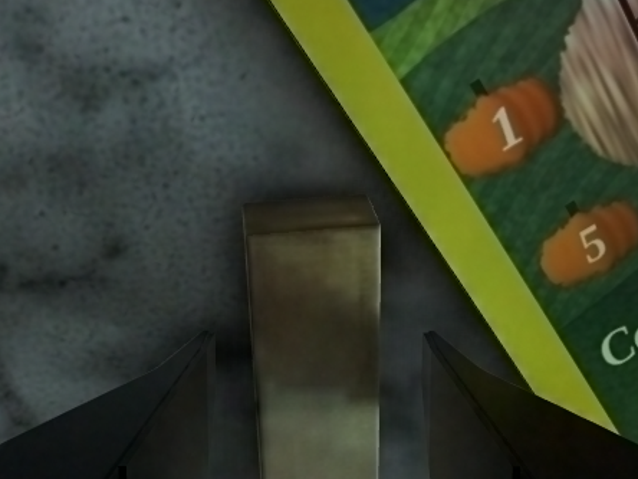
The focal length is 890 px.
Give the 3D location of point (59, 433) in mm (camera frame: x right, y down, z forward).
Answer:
(-36, 27, 124)

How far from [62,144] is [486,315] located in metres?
0.089

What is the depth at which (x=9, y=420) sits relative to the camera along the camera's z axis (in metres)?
0.187

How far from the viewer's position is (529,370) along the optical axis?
7.42 inches

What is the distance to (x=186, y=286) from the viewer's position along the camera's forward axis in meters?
0.178

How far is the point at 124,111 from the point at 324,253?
0.044 meters

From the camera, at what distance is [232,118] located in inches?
6.41

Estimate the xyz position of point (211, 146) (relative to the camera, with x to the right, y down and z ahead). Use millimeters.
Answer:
(-20, -17, 165)

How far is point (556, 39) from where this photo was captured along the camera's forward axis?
0.154 meters

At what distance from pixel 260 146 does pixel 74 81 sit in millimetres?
35

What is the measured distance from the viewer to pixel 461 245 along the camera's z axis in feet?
0.565

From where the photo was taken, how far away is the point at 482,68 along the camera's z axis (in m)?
0.156

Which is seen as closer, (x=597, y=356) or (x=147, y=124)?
(x=147, y=124)

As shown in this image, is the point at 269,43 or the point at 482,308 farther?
the point at 482,308

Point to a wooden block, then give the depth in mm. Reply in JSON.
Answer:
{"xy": [292, 269], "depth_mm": 162}

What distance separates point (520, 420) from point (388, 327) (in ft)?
0.202

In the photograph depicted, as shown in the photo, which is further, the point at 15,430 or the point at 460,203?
the point at 15,430

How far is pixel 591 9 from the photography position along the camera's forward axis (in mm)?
152
